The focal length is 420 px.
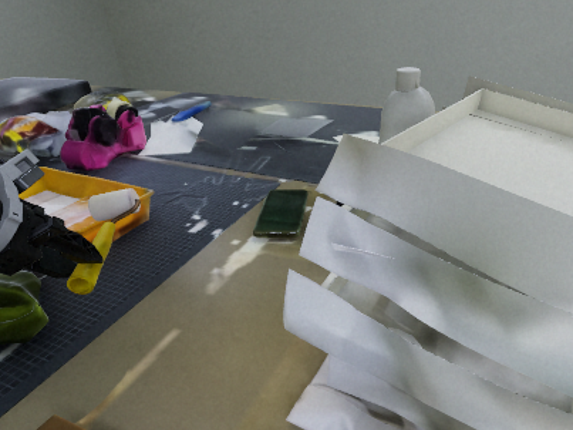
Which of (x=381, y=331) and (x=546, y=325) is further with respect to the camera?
(x=381, y=331)

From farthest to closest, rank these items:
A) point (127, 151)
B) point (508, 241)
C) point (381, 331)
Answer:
point (127, 151)
point (381, 331)
point (508, 241)

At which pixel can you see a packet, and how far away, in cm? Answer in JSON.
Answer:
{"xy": [9, 143], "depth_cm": 113.6}

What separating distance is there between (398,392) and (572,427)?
0.130 meters

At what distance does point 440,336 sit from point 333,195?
0.500 ft

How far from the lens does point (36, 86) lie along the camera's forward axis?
161.4cm

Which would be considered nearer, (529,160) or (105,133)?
(529,160)

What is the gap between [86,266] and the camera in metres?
0.461

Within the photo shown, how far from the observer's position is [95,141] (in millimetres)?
1013

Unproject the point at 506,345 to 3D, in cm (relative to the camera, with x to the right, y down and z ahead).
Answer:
(14.3, 8.4, 25.8)

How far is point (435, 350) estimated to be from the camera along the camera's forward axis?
13.31 inches

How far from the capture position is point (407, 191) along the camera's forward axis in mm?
312

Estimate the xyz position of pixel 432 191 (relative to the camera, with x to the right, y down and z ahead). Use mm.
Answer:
(109, -17, 302)

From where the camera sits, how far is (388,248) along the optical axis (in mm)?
303

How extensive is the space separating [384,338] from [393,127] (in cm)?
34.8

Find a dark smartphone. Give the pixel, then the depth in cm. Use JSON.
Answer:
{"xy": [287, 207], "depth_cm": 75.7}

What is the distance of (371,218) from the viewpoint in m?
0.389

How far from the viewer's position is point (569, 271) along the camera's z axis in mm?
244

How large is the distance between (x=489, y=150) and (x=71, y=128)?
0.900 metres

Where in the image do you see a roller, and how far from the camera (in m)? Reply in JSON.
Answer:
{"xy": [105, 207], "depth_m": 0.585}

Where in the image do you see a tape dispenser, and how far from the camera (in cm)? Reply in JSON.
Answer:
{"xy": [90, 141], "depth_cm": 100.0}
